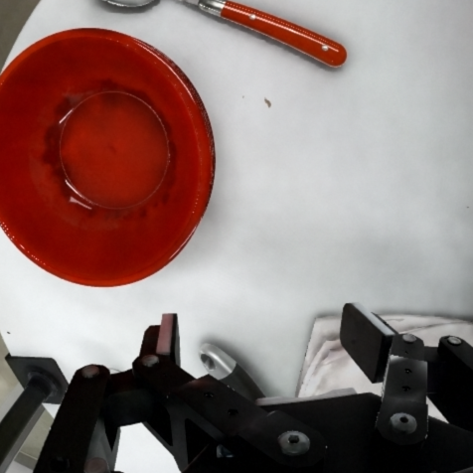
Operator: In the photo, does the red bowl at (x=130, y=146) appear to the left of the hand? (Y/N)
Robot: Y
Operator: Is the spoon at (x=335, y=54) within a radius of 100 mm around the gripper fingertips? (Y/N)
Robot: N
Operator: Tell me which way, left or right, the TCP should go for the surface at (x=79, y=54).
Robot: left
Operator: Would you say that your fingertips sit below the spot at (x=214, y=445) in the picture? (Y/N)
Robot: N
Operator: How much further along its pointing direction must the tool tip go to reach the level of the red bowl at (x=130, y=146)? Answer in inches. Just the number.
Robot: 4.0
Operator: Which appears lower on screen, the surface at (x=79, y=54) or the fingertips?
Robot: the fingertips
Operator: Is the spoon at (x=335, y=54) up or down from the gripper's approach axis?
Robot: up
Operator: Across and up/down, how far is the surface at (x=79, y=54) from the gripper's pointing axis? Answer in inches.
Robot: 3.9 left; 5.6 up
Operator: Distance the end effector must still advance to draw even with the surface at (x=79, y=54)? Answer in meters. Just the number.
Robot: 0.065
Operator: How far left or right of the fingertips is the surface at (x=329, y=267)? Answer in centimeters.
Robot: 7.8 right
